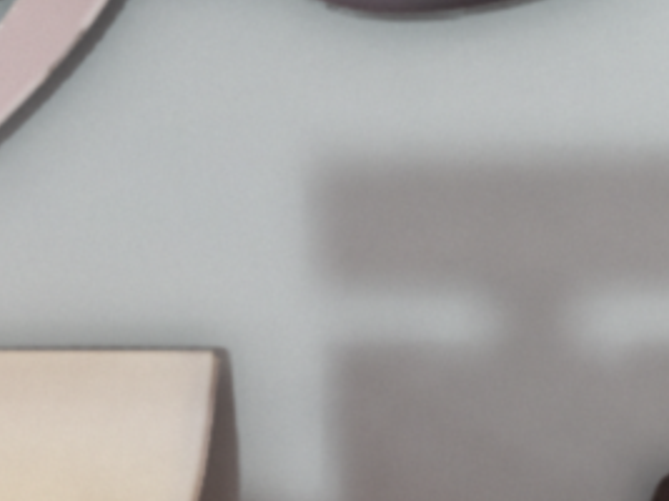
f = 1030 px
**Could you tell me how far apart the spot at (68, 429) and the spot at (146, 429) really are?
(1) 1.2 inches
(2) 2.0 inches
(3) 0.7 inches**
3

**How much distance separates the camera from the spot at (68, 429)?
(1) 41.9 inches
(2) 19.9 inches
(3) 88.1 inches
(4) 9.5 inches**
4

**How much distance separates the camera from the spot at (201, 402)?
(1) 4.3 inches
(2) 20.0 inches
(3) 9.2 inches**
3

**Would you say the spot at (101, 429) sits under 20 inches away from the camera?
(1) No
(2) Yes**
2

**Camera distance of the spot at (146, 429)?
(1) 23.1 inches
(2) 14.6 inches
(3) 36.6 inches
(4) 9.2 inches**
4

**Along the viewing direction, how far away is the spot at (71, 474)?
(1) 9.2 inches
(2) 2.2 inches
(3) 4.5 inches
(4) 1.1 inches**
1

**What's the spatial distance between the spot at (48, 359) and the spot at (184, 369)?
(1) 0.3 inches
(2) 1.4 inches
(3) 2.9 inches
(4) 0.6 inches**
2

